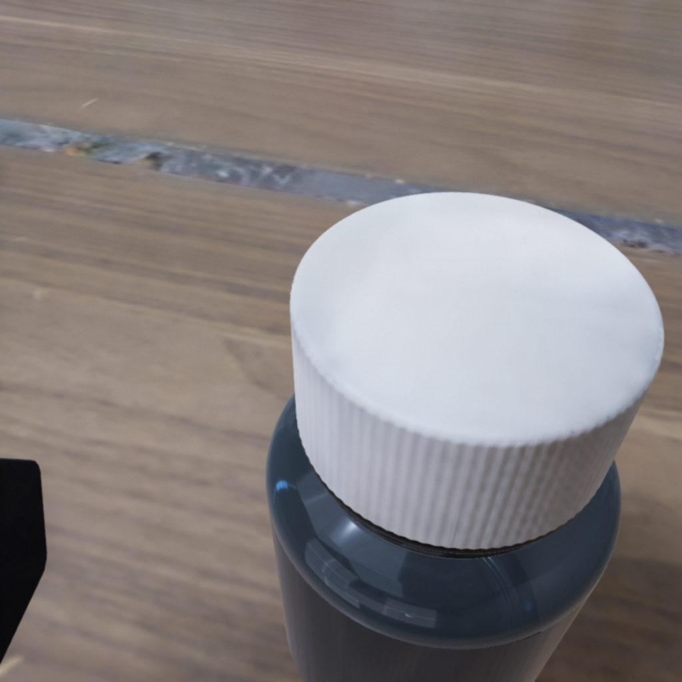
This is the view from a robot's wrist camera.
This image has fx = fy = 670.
Q1. left/right distance from the fingertips to the spot at (52, 666)
Use centimeters.
A1. 5.8 to the left

Q2. Looking at the gripper, is the spot at (525, 12) off to its left or its right?
A2. right

Q3. am I lined up on the spot at (344, 43) to within 5.1 cm
A3. no

Q4. Determine, in the wrist camera frame, whether the TCP must shift up or down to point straight at the spot at (525, 12).
A4. up

